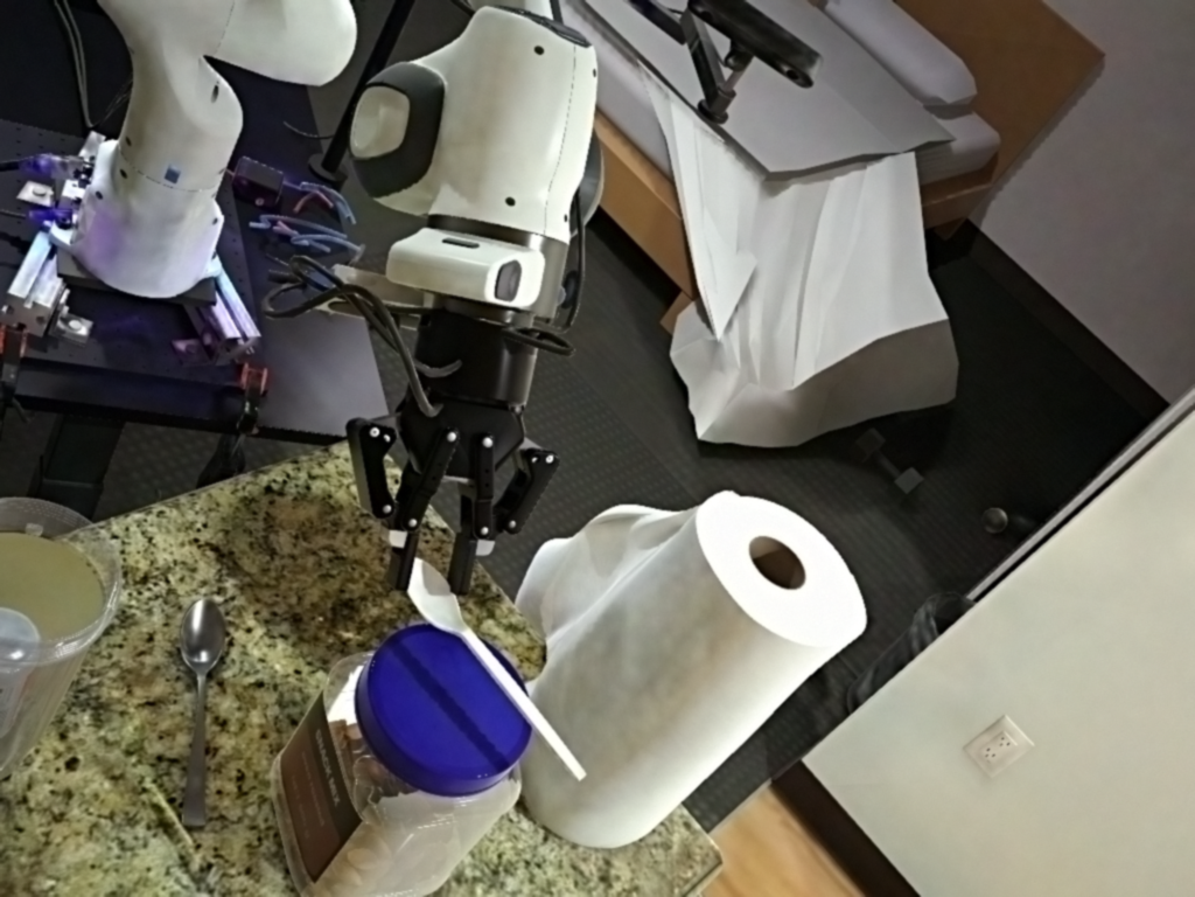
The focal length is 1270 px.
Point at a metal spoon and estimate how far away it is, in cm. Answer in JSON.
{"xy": [208, 633], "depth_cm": 94.5}
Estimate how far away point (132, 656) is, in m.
0.909
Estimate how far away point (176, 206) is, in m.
1.340
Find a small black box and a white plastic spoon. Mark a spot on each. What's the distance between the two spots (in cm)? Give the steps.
Small black box: pixel (247, 178), depth ~ 169.0 cm
White plastic spoon: pixel (439, 604), depth ~ 80.5 cm
Difference across the image ~ 58.5 cm
Depth difference = 169.0 - 80.5 = 88.5 cm
Distance = sqrt(difference across the image**2 + depth difference**2) = sqrt(58.5**2 + 88.5**2) = 106.1 cm
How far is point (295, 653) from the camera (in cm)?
97.9
